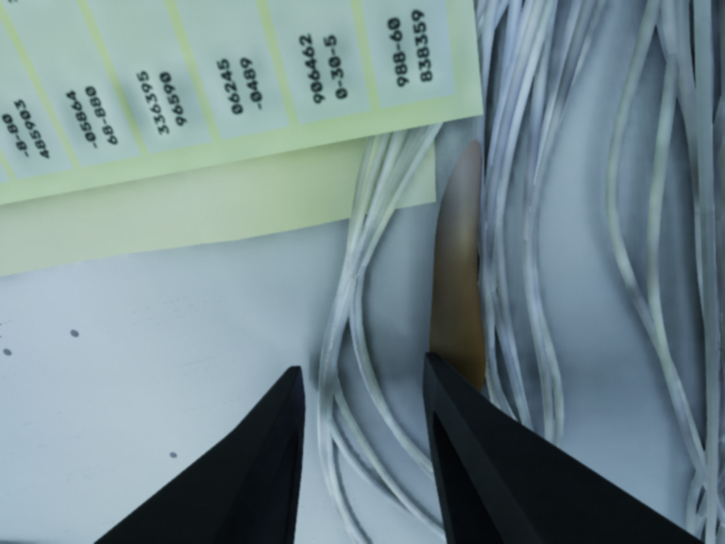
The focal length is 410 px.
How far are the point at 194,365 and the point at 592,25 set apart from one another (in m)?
0.125

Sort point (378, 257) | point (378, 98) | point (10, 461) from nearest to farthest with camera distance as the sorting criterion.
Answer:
point (378, 98) → point (378, 257) → point (10, 461)

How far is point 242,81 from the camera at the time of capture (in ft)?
0.267

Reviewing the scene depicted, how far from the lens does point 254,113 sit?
84mm

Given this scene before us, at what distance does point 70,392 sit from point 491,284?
5.11 inches

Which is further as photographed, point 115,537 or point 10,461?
point 10,461

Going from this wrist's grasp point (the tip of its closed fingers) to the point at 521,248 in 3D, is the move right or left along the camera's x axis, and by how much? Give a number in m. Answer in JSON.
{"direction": "right", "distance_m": 0.038}

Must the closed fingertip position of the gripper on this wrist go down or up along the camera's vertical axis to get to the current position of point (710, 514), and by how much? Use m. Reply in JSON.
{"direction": "down", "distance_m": 0.043}

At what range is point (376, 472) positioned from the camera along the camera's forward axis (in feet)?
0.442

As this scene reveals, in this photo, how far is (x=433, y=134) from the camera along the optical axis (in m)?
0.088

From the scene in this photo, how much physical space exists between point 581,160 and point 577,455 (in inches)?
3.54

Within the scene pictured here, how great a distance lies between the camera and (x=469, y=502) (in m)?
0.088

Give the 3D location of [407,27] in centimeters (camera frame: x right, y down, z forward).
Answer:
(0.8, -4.5, 7.6)

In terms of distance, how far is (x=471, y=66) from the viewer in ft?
0.257

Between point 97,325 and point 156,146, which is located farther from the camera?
point 97,325

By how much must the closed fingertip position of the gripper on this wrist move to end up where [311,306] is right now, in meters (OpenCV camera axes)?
(-0.014, -0.019, -0.001)

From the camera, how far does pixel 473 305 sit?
9.9 centimetres

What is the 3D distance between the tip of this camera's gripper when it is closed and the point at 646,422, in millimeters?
84

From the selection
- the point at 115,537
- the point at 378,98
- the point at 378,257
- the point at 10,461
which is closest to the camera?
the point at 115,537

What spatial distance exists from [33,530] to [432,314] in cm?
17.8

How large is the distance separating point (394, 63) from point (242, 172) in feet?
0.129

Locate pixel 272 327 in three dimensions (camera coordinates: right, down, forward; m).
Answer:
(-0.025, 0.015, 0.114)

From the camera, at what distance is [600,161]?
0.091 meters

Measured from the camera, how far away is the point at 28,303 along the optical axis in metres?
0.115

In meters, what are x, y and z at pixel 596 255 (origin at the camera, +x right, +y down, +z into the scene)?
(0.056, -0.004, 0.100)

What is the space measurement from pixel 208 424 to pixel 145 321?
3.9 cm

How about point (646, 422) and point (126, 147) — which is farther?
point (646, 422)
